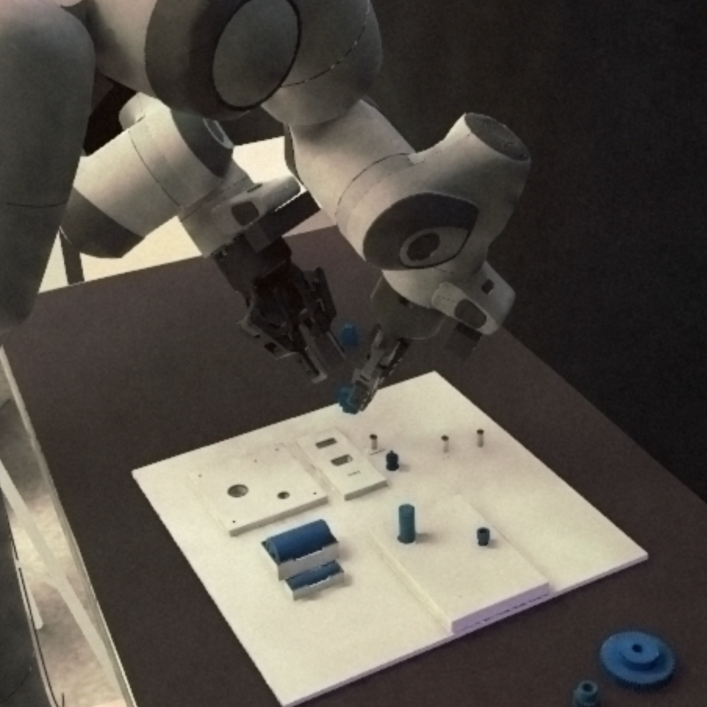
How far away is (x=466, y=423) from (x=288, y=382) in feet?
0.758

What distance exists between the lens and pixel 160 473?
1.337 metres

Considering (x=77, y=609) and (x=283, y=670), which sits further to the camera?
(x=77, y=609)

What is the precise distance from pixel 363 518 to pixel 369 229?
1.112 feet

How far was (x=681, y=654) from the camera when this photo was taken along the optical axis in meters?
1.094

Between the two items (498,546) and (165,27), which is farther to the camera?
(498,546)

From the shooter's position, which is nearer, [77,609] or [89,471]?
[89,471]

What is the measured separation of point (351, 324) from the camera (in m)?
1.608

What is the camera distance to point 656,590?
45.80 inches

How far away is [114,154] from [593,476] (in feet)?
1.937

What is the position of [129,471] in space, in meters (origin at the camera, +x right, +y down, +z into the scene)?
(-0.245, 0.129, 1.353)

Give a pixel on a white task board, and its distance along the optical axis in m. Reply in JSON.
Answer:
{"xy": [438, 463], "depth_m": 1.332}

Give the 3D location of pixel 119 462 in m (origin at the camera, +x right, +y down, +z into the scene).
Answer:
(-0.258, 0.120, 1.368)

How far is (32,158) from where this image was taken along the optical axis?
68.3cm

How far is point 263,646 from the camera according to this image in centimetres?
110.9

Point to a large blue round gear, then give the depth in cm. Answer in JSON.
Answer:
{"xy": [637, 659], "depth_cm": 106.2}

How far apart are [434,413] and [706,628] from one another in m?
0.407

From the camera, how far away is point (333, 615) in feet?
3.741

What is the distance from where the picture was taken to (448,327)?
1.591m
